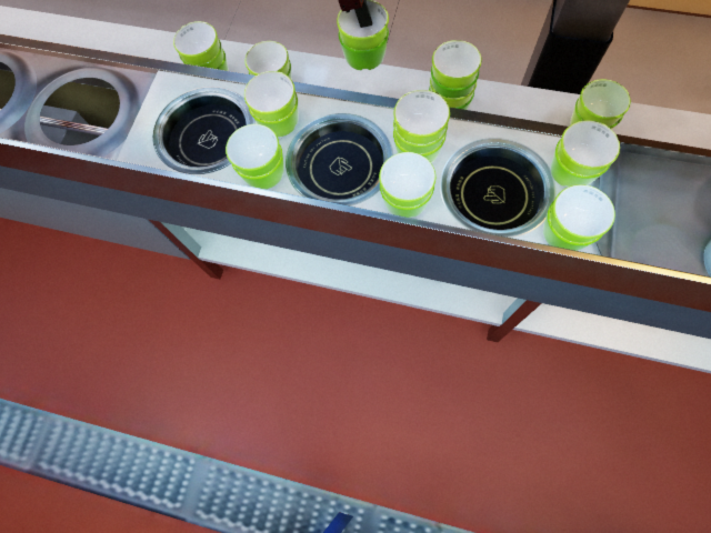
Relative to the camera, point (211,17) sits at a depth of 2.46 metres.
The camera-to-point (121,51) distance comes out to 1.39 metres.
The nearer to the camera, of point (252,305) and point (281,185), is point (281,185).
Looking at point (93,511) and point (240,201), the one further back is point (93,511).
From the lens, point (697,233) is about 0.98 metres away.
